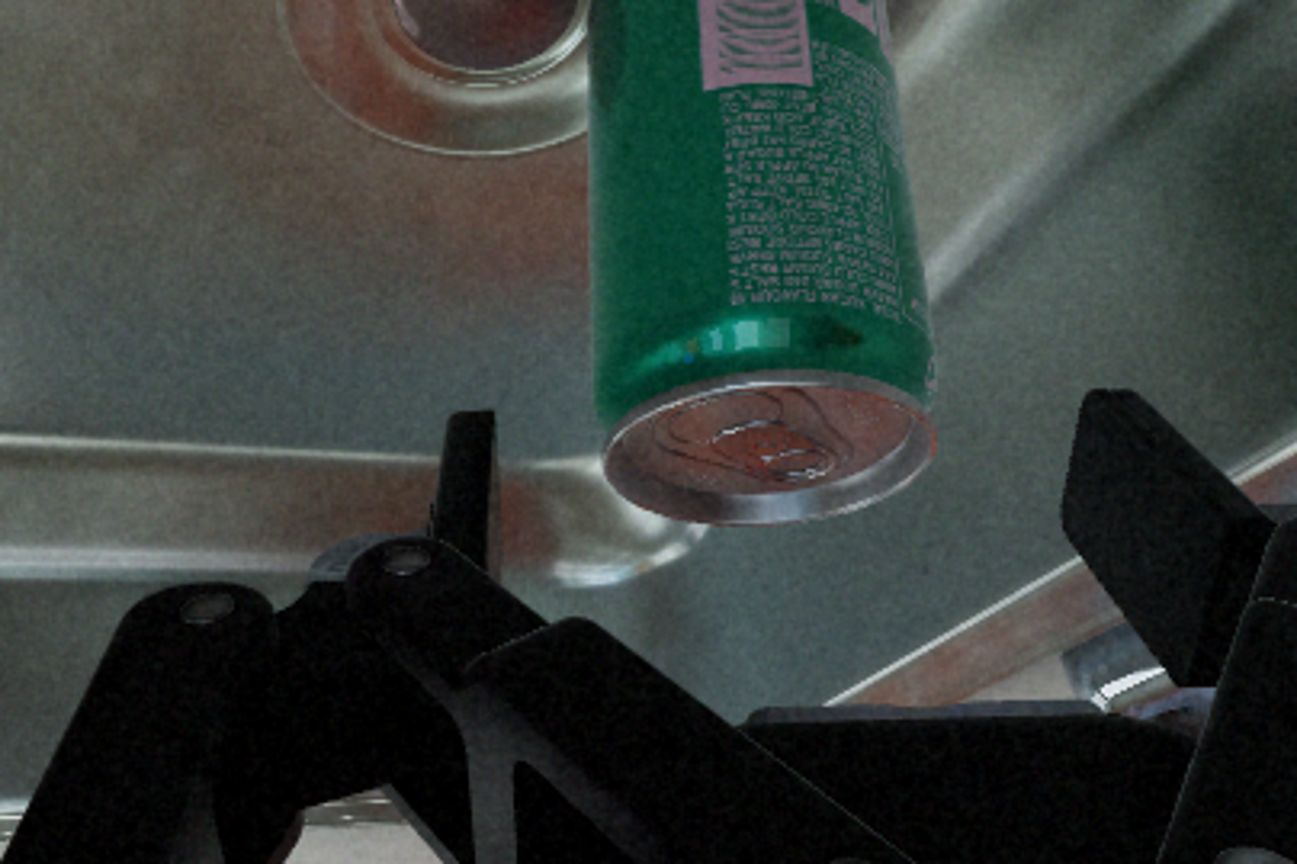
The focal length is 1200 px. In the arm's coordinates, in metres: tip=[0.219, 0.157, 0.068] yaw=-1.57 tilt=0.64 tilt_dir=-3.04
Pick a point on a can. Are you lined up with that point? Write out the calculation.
Can: pixel (691, 27)
Spot straight below the gripper: (761, 363)
Offset right in the picture ~ -0.001 m
Offset up in the picture ~ 0.003 m
Picture right, in the arm's axes = (cos(yaw), sin(yaw)) = (cos(-1.57), sin(-1.57)) = (0.001, -1.000)
Picture up, in the arm's axes = (-sin(yaw), cos(yaw)) = (1.000, 0.001)
Move = offset right * picture right + offset up * picture up = -0.001 * (0.001, -1.000) + 0.003 * (1.000, 0.001) = (0.003, 0.001) m
Goal = tip + move = (0.219, 0.157) + (0.003, 0.001) = (0.222, 0.158) m
Distance to move = sqrt(0.003**2 + 0.001**2) = 0.003 m
Lined up (within 0.02 m)? 0.003 < 0.02, so yes
